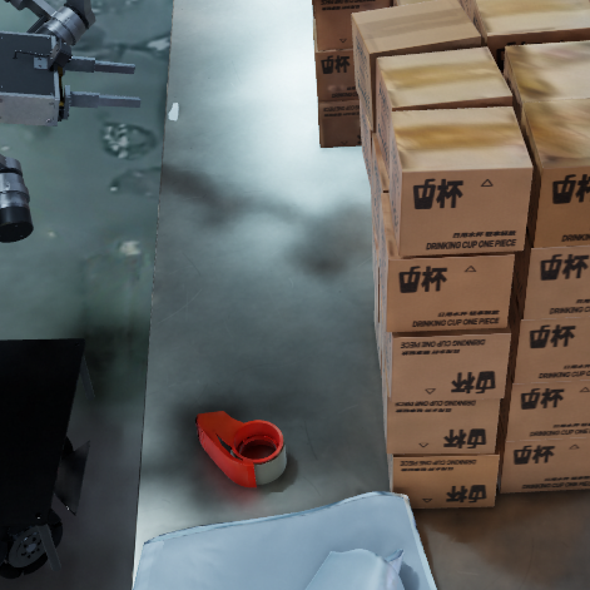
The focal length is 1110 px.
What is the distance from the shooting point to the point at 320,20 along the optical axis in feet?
6.847

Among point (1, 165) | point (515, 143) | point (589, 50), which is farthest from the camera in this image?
point (1, 165)

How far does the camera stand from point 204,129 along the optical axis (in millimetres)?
2373

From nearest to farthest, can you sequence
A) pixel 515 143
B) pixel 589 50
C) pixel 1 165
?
pixel 515 143 → pixel 589 50 → pixel 1 165

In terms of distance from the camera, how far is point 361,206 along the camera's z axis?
2.158 meters

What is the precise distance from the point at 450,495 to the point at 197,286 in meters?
0.636

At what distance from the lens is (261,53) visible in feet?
8.477

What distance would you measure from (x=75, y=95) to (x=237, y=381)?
62.4 centimetres

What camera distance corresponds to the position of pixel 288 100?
2.434 m

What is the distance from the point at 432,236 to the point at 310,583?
53.2cm

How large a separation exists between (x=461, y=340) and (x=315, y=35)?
3.199ft

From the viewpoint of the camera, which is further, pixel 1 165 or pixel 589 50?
pixel 1 165

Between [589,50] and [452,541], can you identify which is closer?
[589,50]

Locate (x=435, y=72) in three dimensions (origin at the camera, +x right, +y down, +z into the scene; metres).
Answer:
(0.177, -0.281, 1.391)

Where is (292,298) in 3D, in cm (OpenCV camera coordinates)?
(-0.5, 0.6, 198.2)

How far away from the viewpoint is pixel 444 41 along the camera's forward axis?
1435 mm

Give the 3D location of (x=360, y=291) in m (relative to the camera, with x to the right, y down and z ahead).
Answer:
(0.116, -0.007, 1.987)

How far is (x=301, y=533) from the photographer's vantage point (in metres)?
1.598

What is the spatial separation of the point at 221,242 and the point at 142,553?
27.36 inches

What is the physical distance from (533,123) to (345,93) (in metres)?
0.938

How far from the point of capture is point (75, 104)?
4.645ft

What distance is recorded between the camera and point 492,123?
1307 millimetres

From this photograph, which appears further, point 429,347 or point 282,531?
point 282,531
